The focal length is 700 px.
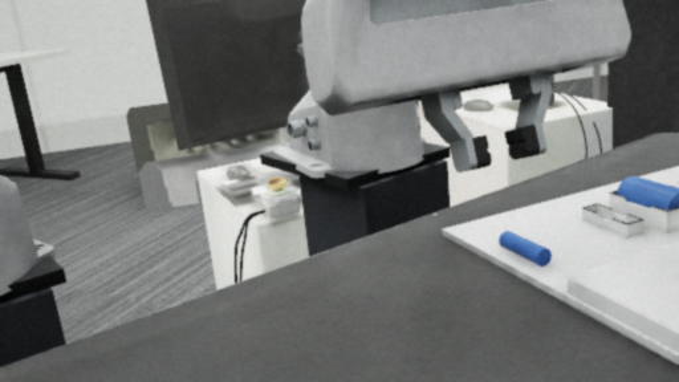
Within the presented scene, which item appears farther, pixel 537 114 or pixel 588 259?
pixel 588 259

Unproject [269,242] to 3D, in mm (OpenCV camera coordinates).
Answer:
(-147, 108, 1472)

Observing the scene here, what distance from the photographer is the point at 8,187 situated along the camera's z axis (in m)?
0.636

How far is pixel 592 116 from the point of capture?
1.951m

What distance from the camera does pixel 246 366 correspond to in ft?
1.526

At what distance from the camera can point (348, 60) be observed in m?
0.352

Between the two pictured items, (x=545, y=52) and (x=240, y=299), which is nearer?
(x=545, y=52)

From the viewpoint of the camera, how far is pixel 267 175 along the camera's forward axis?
5.672 feet

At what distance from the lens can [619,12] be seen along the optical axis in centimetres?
41.9

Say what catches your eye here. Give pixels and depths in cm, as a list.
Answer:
- emergency stop button [281,206]: 147.7 cm
- thin blue rod [513,244]: 57.2 cm
- large blue cylinder [654,191]: 60.3 cm

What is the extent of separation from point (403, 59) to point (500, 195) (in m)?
0.409

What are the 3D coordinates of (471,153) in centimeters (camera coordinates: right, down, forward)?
(7.3, -2.1, 38.7)

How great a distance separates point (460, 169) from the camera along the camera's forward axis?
0.397 m

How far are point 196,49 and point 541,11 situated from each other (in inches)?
47.26

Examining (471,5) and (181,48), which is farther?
(181,48)

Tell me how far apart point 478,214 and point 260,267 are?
0.865 meters

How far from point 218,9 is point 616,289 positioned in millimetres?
1218

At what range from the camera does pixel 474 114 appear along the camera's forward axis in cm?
206.8
